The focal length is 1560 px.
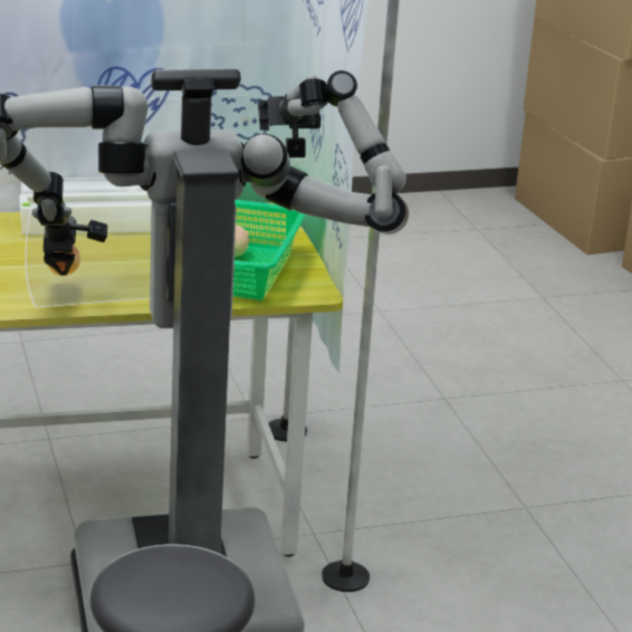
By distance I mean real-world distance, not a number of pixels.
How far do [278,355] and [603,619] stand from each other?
1505 millimetres

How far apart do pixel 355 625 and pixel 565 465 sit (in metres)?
0.991

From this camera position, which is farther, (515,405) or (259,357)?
(515,405)

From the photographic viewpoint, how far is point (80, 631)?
139.36 inches

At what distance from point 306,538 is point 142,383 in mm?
916

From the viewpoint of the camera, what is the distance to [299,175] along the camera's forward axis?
10.748 ft

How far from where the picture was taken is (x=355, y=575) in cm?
388.7

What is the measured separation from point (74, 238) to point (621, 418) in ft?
6.437

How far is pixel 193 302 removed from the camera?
122.41 inches

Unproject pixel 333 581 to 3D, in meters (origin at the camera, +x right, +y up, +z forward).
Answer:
(0.043, -0.656, 3.865)

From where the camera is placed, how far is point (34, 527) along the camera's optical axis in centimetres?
400.5

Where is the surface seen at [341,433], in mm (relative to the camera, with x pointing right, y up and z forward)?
(73, -341, 4518)

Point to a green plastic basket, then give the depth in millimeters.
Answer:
[258,284], 3557 millimeters

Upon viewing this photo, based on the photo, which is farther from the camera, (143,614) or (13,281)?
(13,281)

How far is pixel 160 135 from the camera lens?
3.151m

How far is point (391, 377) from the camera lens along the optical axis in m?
4.836

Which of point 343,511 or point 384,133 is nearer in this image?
point 384,133

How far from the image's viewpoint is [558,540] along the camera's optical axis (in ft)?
13.456

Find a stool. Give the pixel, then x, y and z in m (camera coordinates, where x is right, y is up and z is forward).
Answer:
(146, 610), at (-0.324, -0.563, 2.985)
